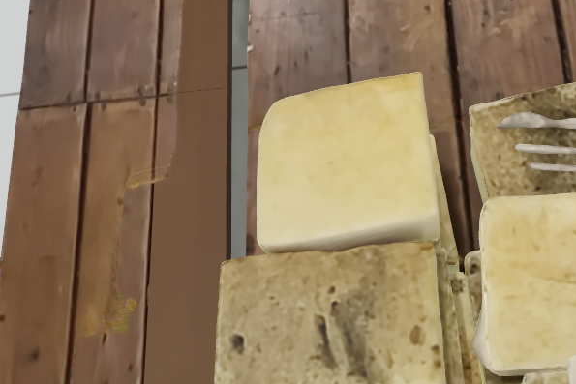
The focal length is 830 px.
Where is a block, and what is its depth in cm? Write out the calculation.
Location: (302, 304)
Opposite edges: (215, 336), (440, 317)
Size in the image = sqrt((440 - 215)^2 + (336 - 317)^2) = 226 px
Actual size ≈ 14.0 cm
Depth = focal length * actual size / size in the image = 830 * 14.0 / 226 = 51.4 cm
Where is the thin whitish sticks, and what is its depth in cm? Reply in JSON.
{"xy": [544, 149], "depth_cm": 59.0}
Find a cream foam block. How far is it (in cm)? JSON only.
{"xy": [495, 155], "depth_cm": 59.5}
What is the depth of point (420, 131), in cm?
55.5
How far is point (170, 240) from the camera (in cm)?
102.3
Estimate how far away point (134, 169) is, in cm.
106.7
